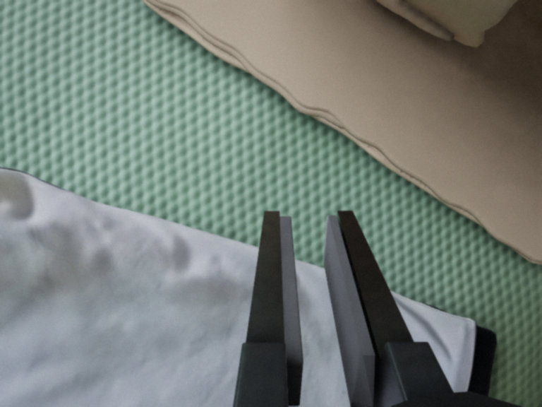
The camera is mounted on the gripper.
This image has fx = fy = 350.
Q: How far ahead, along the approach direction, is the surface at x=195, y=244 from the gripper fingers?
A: Approximately 3.3 cm.
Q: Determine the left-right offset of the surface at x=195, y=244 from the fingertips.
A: About 4.1 cm left.
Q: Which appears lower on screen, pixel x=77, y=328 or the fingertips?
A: Pixel x=77, y=328 is lower in the image.
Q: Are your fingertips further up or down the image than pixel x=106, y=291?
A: In the image, the fingertips appear further up.
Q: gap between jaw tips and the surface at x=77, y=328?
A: That's about 9.5 cm.
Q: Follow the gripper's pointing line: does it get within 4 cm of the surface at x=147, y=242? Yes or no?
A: No.
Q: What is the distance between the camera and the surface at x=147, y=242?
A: That's 12.9 cm.
